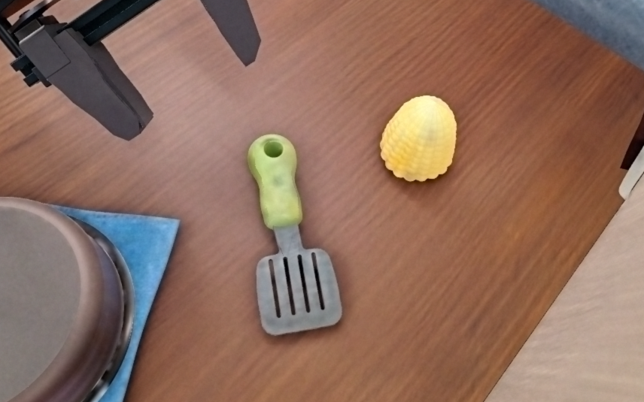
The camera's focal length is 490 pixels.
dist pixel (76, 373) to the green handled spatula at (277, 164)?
116mm.
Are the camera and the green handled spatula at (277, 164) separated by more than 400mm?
No.
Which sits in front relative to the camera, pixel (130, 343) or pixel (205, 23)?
Pixel (130, 343).
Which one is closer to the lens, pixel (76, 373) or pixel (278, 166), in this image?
Pixel (76, 373).
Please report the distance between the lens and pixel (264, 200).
223mm.
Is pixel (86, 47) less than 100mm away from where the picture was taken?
No.
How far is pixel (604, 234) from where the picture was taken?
240mm.
